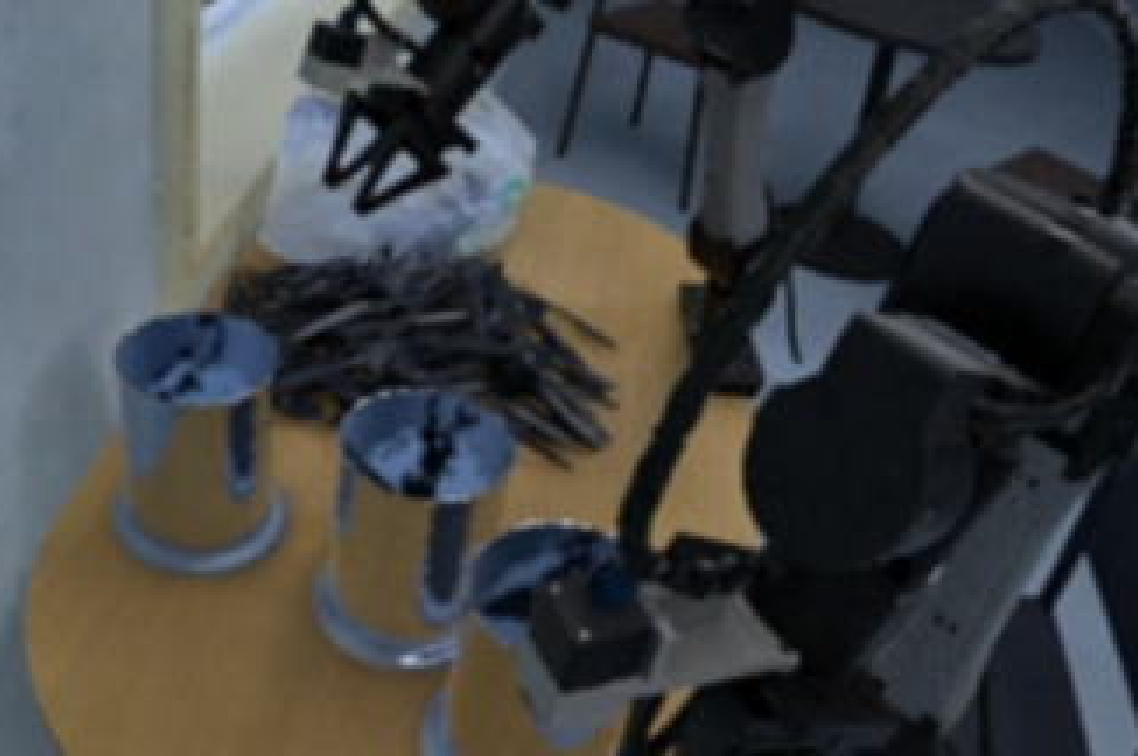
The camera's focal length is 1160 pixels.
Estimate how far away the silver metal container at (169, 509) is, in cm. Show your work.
Real size ≈ 21.7 cm
Opposite edges: (201, 312), (201, 577)
Apparent size = 577 − 312 = 265 px
Depth = focal length × real size / apparent size = 1160 × 21.7 / 265 = 95.0 cm
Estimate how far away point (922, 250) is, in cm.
36.6
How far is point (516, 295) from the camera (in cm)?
129.9
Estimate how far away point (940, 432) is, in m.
0.306
